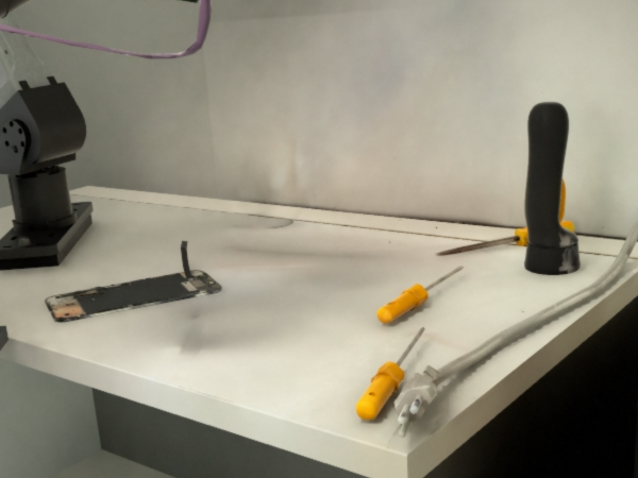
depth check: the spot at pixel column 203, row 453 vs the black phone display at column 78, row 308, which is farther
The spot at pixel column 203, row 453 is more distant.

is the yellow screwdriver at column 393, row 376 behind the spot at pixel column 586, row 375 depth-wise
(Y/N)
N

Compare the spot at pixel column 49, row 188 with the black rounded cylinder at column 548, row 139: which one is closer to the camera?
The black rounded cylinder at column 548, row 139, I think.

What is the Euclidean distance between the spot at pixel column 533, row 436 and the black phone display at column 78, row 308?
Around 38.5 centimetres.

